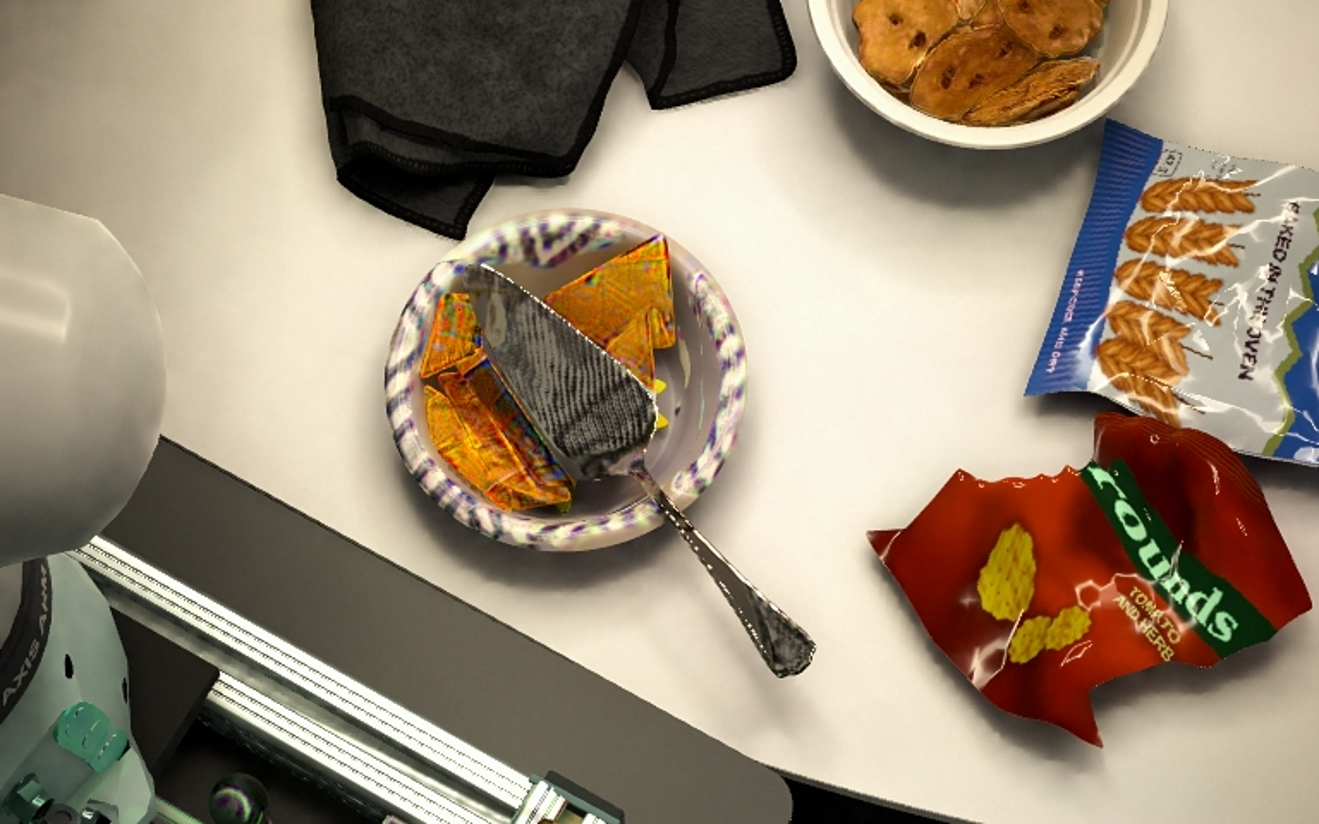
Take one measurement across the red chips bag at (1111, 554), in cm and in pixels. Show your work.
Real size ≈ 14.4 cm
Edge pixels: (951, 659), (1246, 468)
Size in the image = √((1246 - 951)² + (659 - 468)²) = 351 px
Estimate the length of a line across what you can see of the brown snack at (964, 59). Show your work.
Real size ≈ 3.3 cm
Edge pixels: (949, 34), (987, 99)
Size in the image = √((987 - 949)² + (99 - 34)²) = 75 px
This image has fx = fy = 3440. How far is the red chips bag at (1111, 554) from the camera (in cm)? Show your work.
Depth = focal length × real size / size in the image = 3440 × 14.4 / 351 = 141.1 cm
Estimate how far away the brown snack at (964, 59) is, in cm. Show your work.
Depth = focal length × real size / size in the image = 3440 × 3.3 / 75 = 151.4 cm
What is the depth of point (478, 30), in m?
1.490
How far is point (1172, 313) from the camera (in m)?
1.453
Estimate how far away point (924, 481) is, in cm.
145.5
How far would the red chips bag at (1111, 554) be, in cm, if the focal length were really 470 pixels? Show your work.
Depth = focal length × real size / size in the image = 470 × 14.4 / 351 = 19.3 cm
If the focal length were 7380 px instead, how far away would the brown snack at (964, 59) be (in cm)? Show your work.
Depth = focal length × real size / size in the image = 7380 × 3.3 / 75 = 324.7 cm
